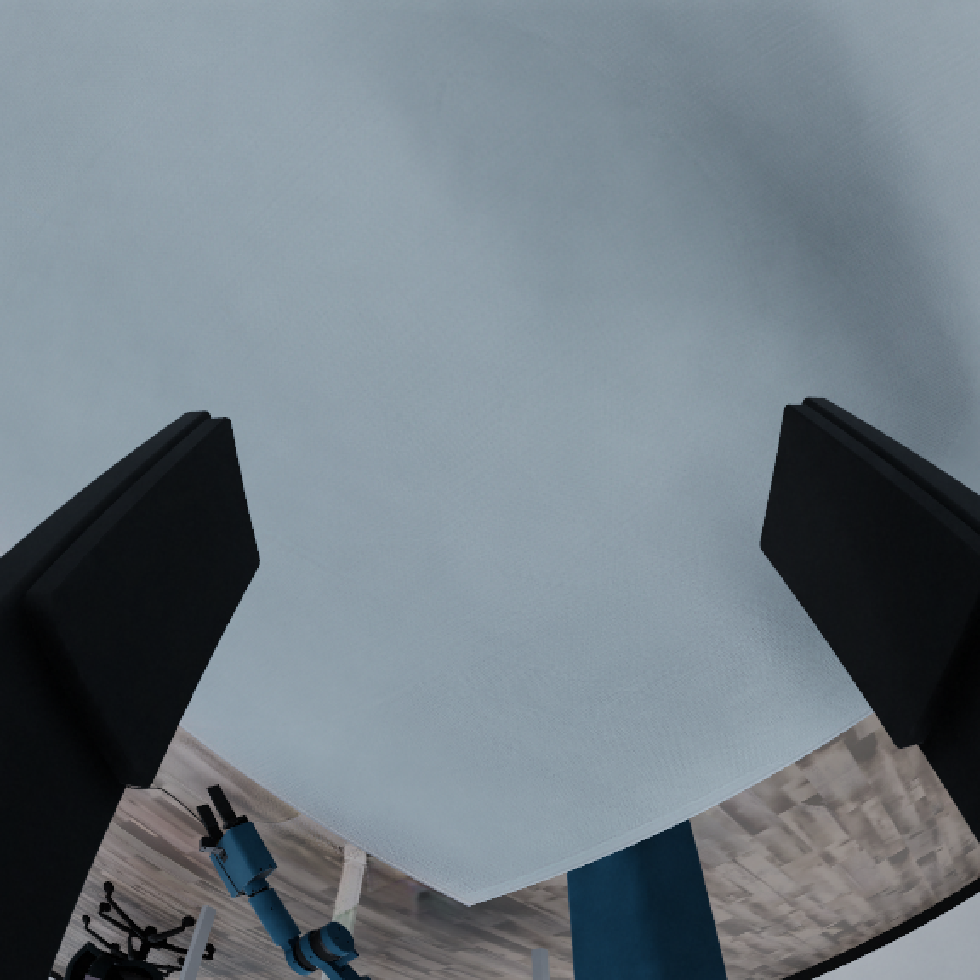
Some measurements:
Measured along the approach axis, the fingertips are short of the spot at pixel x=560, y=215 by 17.8 cm.
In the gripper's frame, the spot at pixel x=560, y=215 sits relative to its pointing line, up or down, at 3.5 cm up.
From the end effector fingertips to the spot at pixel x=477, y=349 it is 18.1 cm.
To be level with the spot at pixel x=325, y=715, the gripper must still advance 18.1 cm.
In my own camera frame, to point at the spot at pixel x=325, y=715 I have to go down.
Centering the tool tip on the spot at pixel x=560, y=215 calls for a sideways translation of 2.8 cm right.
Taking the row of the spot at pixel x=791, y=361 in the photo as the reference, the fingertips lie below it.
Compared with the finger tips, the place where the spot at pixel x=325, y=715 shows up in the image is lower.
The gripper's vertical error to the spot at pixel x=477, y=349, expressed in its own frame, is 2.2 cm down.
